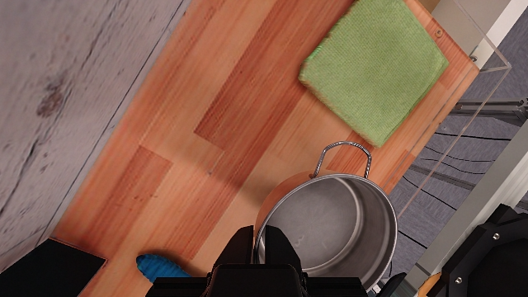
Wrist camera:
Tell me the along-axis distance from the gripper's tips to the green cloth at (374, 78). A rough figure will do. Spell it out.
Seven centimetres.

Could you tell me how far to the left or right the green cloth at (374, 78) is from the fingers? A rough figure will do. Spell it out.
Ten centimetres right.

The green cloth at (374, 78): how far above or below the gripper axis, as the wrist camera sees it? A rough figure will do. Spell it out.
Eleven centimetres up.

